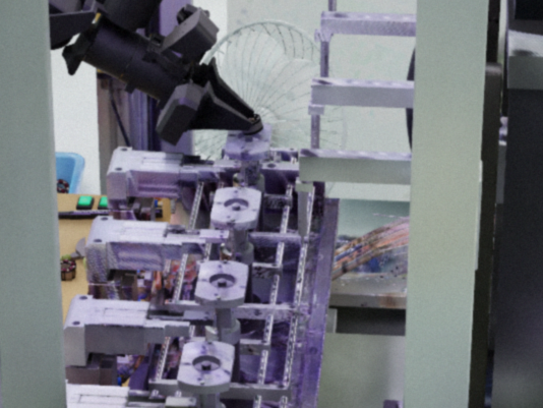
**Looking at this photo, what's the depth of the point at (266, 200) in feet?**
9.0

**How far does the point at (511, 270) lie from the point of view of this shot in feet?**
7.6

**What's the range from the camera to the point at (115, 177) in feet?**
8.5

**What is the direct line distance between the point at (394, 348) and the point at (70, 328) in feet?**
2.3

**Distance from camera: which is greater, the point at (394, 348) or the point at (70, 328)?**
point at (394, 348)

